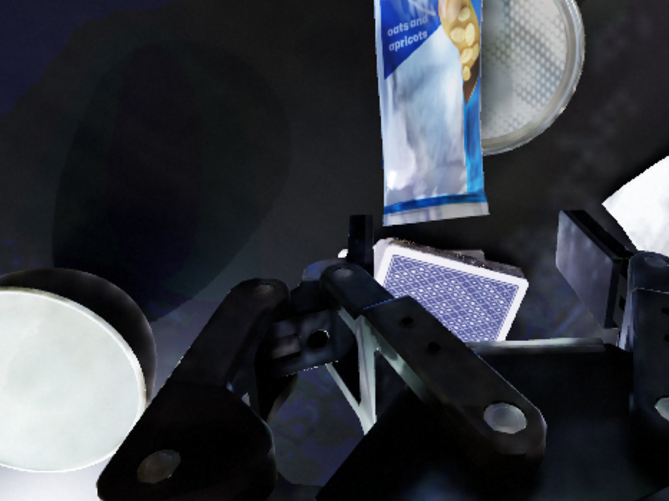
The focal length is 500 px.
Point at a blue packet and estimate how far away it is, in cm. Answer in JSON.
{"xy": [434, 156], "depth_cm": 21.0}
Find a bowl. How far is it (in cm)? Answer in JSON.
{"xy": [73, 370], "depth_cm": 31.0}
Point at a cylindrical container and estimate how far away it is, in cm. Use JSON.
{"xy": [546, 118], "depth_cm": 22.4}
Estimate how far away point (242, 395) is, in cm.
9.3
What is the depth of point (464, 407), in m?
0.074
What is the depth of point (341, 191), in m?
0.295
